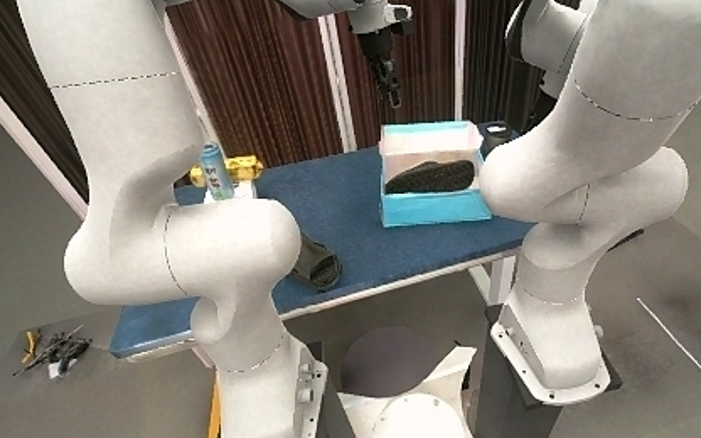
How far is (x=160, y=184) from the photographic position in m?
0.432

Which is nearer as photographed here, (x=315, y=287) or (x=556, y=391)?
(x=556, y=391)

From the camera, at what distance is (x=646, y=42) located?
0.238 m

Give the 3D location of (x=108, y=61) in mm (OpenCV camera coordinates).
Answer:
(-202, -133, 369)

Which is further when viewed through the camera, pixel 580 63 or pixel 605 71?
pixel 580 63

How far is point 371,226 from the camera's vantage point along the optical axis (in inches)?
39.75

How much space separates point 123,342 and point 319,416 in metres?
0.475

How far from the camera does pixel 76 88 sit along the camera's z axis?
1.227ft

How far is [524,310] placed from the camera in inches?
23.43

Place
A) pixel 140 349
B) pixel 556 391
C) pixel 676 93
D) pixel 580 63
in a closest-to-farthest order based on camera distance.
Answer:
pixel 676 93 < pixel 580 63 < pixel 556 391 < pixel 140 349

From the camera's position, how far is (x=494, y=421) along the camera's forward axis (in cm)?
87.0

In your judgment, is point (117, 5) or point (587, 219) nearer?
point (117, 5)

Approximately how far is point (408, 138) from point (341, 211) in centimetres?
37.7

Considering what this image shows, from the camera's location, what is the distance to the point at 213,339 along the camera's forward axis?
0.524 m

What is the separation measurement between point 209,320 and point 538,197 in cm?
44.7

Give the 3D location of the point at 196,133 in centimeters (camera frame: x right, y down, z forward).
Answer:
(-15.7, -8.8, 43.5)

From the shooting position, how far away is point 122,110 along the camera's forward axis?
0.382 meters

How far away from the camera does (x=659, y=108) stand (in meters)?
0.269

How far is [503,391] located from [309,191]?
2.499ft

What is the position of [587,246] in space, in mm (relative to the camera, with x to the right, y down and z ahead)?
(322, 38, 473)

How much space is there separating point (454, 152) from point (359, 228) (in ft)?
1.121

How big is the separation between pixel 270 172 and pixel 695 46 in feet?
3.864

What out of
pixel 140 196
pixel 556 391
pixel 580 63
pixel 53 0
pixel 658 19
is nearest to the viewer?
pixel 658 19
